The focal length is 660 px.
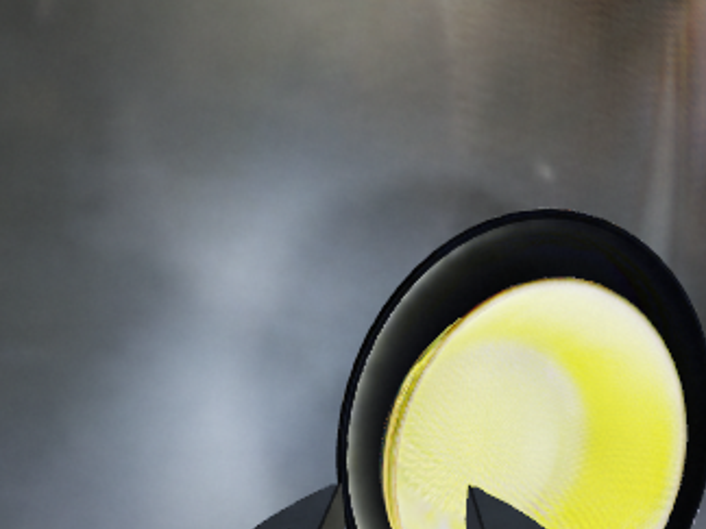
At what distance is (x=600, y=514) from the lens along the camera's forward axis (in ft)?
0.70

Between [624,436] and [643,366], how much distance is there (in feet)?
0.10

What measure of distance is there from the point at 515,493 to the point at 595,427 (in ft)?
0.13

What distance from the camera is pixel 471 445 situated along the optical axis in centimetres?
22.4

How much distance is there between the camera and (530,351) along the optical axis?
230mm

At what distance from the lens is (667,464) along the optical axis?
202mm

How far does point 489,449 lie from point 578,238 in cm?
8.2

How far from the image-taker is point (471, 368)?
0.741 ft

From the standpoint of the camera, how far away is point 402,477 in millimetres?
211

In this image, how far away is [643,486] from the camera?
0.21 meters

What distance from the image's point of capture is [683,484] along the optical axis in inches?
8.59

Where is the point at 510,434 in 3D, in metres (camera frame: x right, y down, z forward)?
(0.058, 0.062, 0.230)

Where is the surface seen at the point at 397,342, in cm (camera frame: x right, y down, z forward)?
(1.5, 2.6, 21.5)

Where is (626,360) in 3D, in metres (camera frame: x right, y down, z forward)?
(0.095, 0.033, 0.213)

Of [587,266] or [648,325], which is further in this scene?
[587,266]

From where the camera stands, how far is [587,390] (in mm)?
229

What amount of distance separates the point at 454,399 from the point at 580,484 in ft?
0.20

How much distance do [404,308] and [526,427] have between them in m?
0.07

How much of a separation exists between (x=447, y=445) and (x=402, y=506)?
29mm
